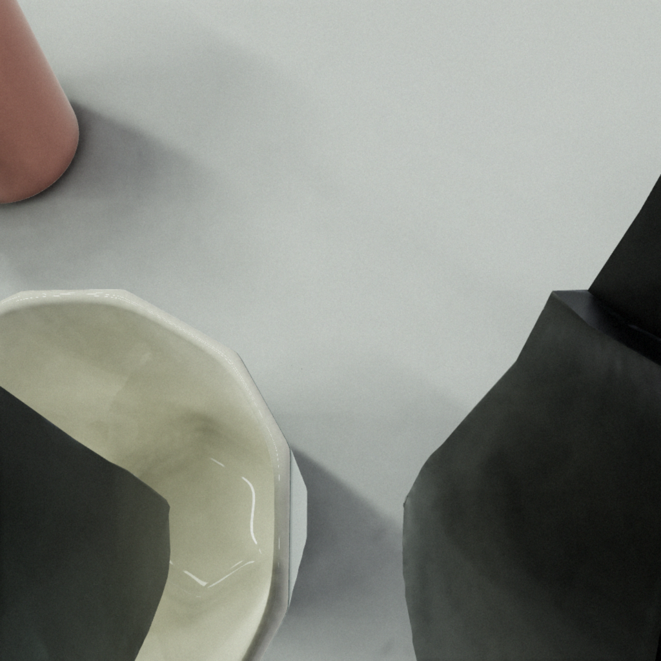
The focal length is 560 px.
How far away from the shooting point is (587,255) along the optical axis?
8.84 inches

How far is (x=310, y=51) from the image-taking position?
10.11 inches

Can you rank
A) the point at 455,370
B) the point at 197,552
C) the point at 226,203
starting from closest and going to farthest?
the point at 197,552 < the point at 455,370 < the point at 226,203

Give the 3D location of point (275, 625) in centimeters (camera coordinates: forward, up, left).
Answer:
(8.7, -4.6, 0.8)

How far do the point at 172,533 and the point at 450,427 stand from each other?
4.14 inches

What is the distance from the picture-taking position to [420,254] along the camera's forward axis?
0.743 ft

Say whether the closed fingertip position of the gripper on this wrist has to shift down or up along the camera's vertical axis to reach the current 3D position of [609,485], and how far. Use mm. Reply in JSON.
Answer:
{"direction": "up", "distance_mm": 16}

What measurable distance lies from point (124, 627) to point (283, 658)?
137 millimetres

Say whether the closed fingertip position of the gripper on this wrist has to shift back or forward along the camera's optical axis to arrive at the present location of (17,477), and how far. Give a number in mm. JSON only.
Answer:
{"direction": "back", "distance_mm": 39}

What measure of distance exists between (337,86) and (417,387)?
0.458 ft

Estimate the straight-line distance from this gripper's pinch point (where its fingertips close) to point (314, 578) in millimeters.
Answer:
124

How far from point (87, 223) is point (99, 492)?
19.9 centimetres

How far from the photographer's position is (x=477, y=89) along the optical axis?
249 mm

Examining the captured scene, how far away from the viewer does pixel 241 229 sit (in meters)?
0.232

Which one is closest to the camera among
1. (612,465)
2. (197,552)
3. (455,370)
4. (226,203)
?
(612,465)

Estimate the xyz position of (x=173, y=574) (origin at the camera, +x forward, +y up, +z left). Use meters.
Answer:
(0.187, -0.081, 0.052)

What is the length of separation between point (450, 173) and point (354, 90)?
0.059 metres

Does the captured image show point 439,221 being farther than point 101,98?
No

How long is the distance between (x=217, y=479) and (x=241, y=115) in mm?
156

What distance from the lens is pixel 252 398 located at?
9.7 cm

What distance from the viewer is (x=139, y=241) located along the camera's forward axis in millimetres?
232

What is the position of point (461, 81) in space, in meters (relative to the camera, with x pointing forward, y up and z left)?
(0.250, 0.111, -0.058)

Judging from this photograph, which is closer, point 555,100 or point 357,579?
point 357,579

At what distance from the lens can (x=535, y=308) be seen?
219 mm

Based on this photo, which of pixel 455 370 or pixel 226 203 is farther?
pixel 226 203

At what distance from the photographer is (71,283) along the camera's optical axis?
227 mm

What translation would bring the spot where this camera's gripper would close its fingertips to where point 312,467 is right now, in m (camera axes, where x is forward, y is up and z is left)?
(0.118, -0.026, 0.000)
